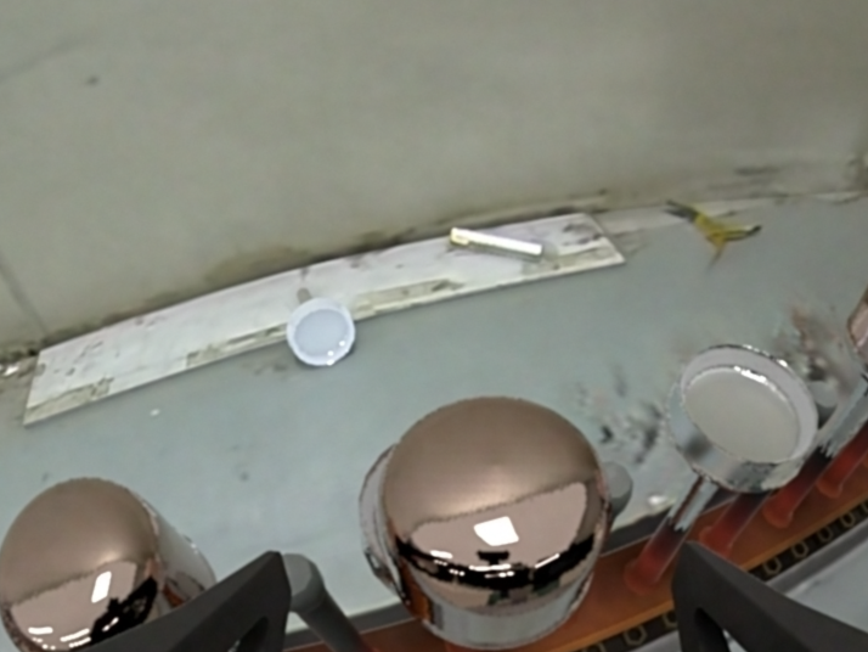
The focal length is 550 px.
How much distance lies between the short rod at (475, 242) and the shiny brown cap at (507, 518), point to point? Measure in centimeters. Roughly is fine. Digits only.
44
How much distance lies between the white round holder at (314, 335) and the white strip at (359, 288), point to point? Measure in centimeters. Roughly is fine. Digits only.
8
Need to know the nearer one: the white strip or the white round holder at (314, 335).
white round holder
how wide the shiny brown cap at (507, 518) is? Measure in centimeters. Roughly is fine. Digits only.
5
